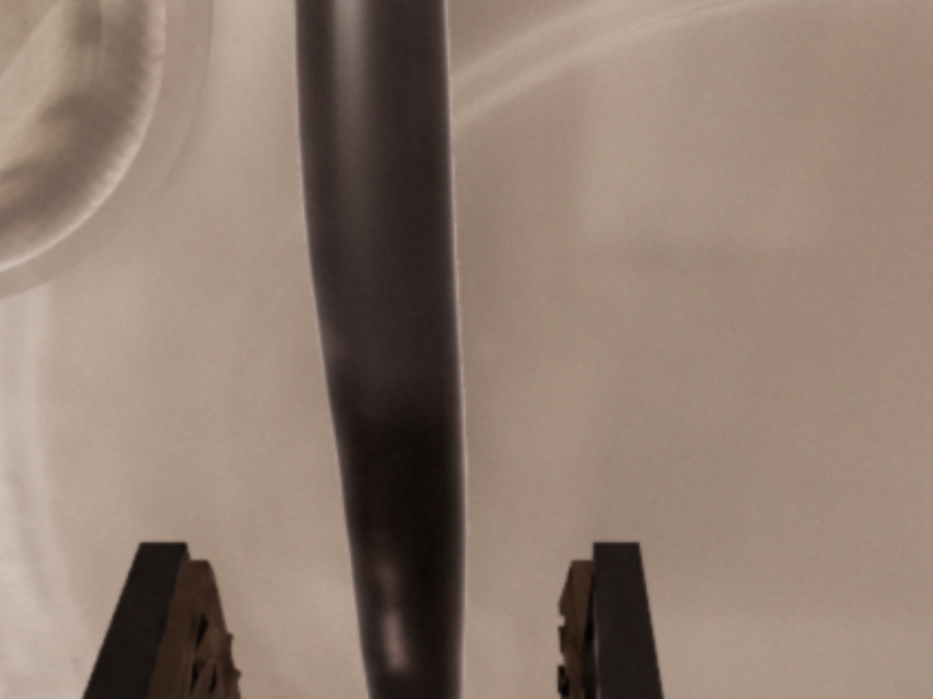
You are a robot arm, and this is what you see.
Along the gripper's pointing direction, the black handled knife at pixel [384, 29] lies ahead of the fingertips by 2.2 centimetres.
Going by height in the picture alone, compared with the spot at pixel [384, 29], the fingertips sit lower.
